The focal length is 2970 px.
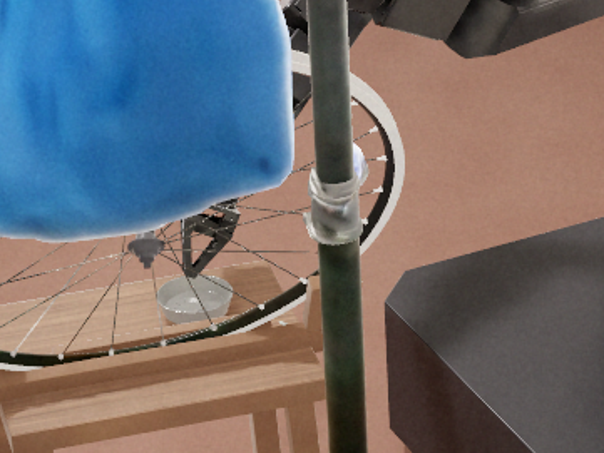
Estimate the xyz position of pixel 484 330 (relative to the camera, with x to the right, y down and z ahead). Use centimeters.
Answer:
(24.6, 14.0, 400.6)

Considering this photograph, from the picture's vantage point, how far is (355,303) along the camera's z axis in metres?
3.19

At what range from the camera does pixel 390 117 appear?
3.45 metres

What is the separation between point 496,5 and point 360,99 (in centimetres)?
27.4

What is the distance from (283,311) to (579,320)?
496 mm

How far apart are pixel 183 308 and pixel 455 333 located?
0.40 m

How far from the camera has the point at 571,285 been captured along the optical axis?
4100 millimetres

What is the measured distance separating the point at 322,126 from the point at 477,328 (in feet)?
3.22

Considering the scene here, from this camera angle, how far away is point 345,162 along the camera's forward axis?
3.11 metres

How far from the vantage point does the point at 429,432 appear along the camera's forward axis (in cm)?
405.1

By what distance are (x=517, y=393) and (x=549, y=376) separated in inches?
2.28

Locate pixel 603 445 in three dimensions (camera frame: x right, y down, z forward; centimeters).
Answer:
(38.0, 27.7, 374.4)

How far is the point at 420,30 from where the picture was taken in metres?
3.17

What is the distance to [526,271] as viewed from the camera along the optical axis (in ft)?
13.58

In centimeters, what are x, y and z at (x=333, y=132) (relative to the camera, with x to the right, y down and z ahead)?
(3.3, -9.7, 308.5)

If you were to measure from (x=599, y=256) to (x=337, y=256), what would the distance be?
1.08 m

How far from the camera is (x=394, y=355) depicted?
410.4cm

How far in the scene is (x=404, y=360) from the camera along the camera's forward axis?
407.3 cm
